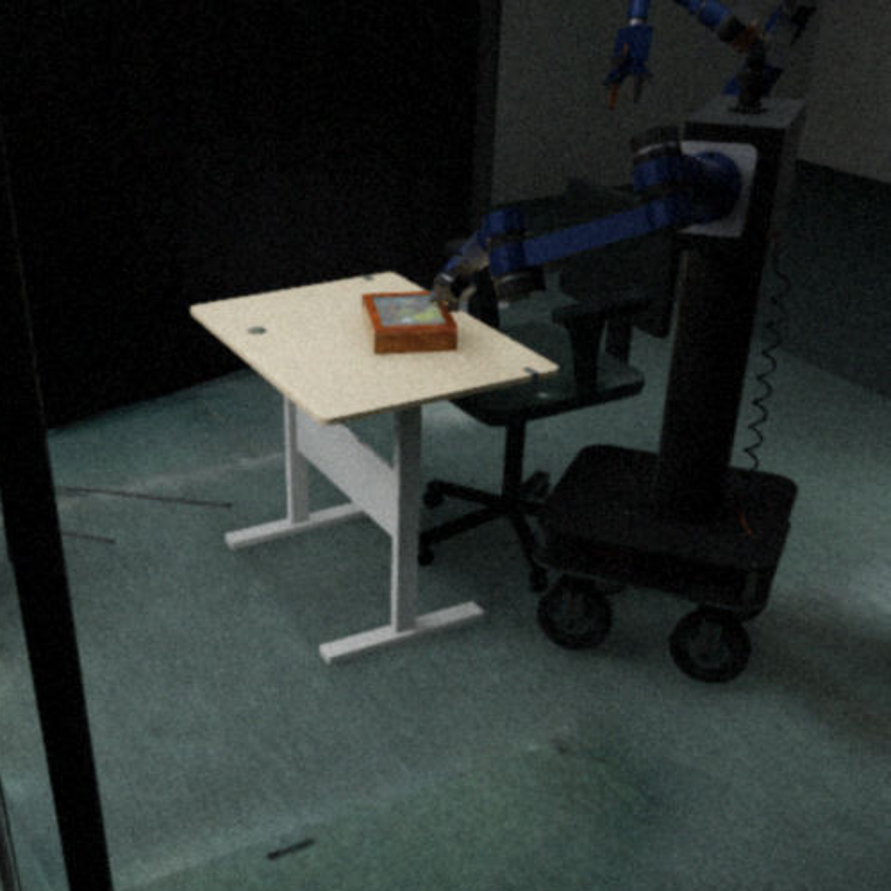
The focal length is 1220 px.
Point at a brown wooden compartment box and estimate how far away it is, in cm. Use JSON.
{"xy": [402, 327], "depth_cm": 282.7}
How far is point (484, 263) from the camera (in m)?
2.384
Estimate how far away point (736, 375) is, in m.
2.594
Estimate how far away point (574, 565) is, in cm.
279.1
